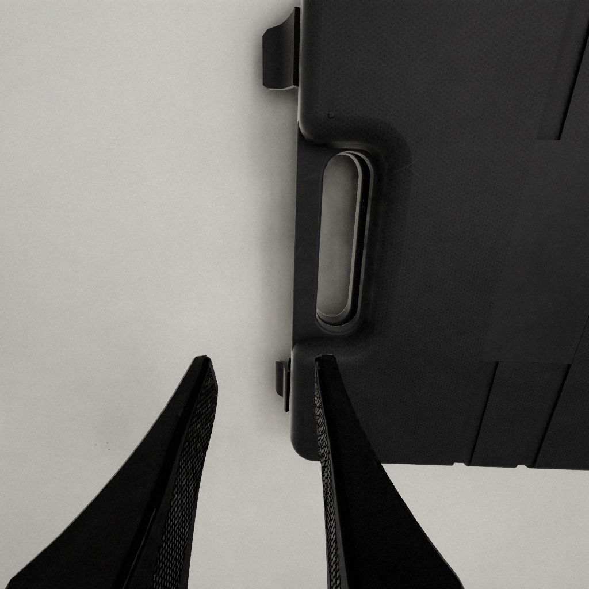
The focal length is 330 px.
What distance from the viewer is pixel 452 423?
19.7 cm

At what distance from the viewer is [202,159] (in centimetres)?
20.0

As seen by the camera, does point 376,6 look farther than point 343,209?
No

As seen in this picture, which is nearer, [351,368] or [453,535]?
[351,368]

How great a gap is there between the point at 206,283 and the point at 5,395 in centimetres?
18.7

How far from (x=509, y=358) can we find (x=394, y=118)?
138 millimetres

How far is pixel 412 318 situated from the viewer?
17.4cm

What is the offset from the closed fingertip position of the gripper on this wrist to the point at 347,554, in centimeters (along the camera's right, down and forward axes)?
(2.1, 2.3, -5.7)

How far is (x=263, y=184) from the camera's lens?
20.5cm

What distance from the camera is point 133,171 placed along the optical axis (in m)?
0.203

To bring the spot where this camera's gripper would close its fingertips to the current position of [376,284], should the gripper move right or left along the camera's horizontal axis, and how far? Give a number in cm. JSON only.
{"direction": "right", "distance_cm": 5.3}

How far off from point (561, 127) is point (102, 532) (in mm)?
210

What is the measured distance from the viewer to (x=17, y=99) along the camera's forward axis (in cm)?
19.1

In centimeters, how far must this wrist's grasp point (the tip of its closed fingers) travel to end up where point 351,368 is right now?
7.7

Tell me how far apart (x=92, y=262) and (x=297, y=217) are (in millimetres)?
146

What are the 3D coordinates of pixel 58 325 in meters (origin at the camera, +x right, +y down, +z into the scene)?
(-0.168, 0.022, 0.238)

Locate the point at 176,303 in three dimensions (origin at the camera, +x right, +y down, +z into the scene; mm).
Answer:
(-82, 6, 231)

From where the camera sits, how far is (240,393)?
0.834 ft

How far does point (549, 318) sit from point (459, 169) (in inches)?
3.67

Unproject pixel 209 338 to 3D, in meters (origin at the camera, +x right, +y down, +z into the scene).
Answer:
(-0.061, 0.032, 0.239)

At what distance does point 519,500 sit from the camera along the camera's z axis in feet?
0.937

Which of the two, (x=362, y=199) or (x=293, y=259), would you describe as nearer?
(x=362, y=199)

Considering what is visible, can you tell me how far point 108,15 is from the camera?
6.99 inches

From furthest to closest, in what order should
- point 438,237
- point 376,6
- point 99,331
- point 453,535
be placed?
point 453,535 > point 99,331 > point 438,237 > point 376,6

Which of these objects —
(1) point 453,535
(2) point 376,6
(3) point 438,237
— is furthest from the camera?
(1) point 453,535

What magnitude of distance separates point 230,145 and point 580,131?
0.558 ft

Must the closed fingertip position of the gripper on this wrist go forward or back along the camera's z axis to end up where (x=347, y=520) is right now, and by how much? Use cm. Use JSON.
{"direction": "back", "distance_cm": 5.1}
